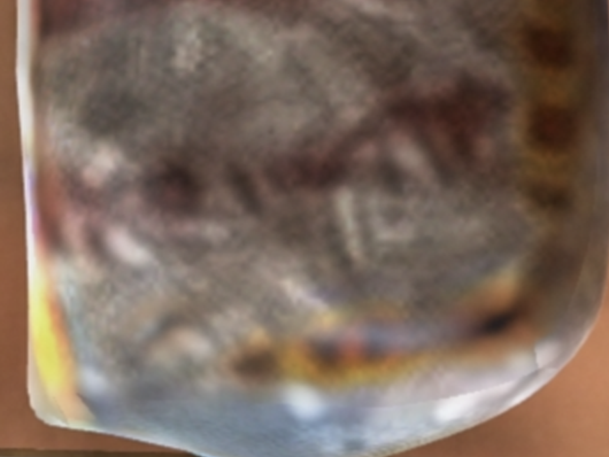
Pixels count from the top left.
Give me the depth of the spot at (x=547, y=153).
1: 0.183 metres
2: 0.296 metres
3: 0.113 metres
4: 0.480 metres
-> 1
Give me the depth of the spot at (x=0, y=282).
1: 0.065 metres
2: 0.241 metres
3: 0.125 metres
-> 2
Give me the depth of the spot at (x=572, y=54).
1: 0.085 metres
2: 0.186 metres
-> 2
